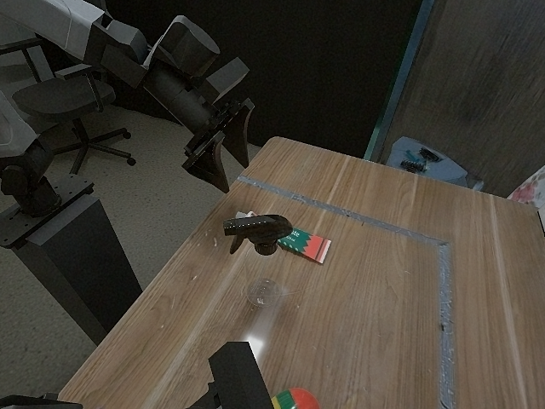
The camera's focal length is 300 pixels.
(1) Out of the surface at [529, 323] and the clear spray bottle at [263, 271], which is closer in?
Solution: the clear spray bottle at [263, 271]
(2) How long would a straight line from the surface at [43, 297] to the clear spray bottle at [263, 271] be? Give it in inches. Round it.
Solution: 58 in
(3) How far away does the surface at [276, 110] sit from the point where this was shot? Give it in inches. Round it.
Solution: 83 in
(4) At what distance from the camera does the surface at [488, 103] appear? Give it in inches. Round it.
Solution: 65 in
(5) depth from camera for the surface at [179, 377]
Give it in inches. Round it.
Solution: 16 in
